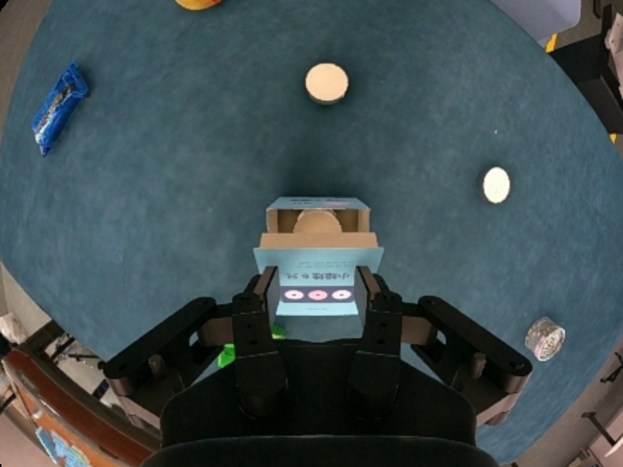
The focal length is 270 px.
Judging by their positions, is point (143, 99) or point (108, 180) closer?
point (143, 99)

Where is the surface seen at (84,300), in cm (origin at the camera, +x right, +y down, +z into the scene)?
(-34.2, 9.8, 29.6)

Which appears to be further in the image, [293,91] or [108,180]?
[108,180]

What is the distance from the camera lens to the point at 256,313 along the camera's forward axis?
3.54 inches

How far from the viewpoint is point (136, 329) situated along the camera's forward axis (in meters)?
0.30

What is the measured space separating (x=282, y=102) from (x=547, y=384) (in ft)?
2.17

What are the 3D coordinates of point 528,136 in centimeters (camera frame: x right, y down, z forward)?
(25.4, -11.6, 23.0)

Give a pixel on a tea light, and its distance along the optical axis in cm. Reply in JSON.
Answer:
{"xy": [490, 184], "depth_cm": 23.3}

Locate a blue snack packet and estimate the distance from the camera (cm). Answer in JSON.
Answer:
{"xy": [53, 108], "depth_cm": 19.5}

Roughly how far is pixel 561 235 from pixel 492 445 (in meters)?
0.49

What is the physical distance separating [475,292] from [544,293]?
0.455 ft

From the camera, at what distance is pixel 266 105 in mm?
235

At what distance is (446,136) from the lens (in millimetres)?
237

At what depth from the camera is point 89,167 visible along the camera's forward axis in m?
0.25

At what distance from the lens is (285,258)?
151 millimetres

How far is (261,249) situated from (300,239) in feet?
0.07

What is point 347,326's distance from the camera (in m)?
0.29

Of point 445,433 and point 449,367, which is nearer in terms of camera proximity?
point 445,433

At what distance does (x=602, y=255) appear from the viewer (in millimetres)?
263

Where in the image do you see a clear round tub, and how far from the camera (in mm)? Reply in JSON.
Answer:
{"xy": [533, 340], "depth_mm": 279}
